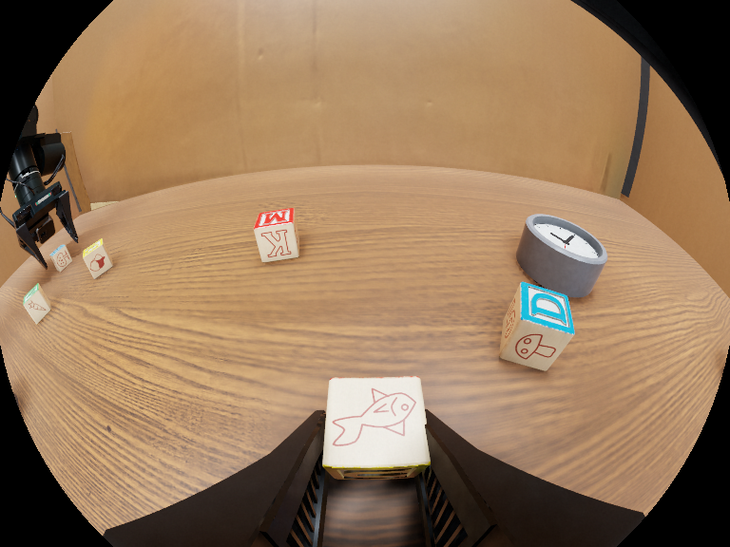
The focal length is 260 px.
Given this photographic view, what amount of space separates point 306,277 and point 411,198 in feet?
0.59

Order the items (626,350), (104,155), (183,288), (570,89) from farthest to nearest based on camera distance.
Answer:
(104,155)
(570,89)
(183,288)
(626,350)

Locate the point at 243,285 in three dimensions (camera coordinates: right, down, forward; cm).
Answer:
(-8.4, 0.8, 16.4)

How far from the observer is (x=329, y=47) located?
304 mm

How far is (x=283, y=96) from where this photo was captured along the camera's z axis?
1.163ft

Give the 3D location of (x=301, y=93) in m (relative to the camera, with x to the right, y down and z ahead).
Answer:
(-0.108, -0.308, 0.354)

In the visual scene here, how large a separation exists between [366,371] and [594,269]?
166mm

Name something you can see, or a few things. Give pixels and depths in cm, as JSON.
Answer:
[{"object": "clock", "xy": [544, 251], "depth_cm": 14.6}, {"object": "block", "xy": [523, 329], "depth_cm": 9.7}]

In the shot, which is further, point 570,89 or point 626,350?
point 570,89

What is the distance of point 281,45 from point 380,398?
19.74 inches

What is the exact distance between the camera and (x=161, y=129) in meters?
0.36

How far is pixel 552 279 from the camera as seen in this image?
14.6cm

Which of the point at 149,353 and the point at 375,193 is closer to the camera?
the point at 149,353

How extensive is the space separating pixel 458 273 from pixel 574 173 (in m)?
0.52

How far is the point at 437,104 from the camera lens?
0.36 meters

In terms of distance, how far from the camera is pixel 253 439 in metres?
0.08

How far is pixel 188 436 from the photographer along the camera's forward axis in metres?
0.08

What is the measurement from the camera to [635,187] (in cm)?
35.7
